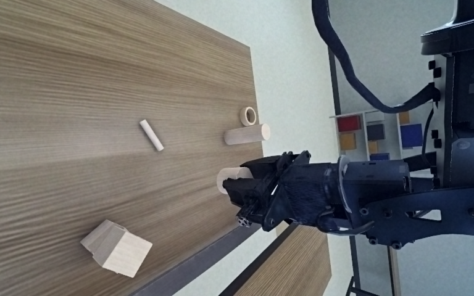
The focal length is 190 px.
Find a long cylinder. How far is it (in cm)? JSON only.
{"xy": [258, 132], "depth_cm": 33.5}
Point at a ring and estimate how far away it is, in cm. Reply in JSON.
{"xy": [252, 122], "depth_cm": 44.7}
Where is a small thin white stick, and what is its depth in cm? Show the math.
Location: (153, 137)
Edge pixels: (142, 120), (161, 149)
Span in pixels = √((161 − 142)² + (149 − 120)²) = 35 px
Physical span ≈ 4.7 cm
Depth = focal length × physical span / span in pixels = 190 × 4.7 / 35 = 25.5 cm
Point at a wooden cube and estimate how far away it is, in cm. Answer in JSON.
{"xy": [89, 240], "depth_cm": 20.3}
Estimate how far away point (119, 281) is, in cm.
23.6
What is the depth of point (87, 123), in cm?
22.4
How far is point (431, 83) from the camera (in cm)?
11.2
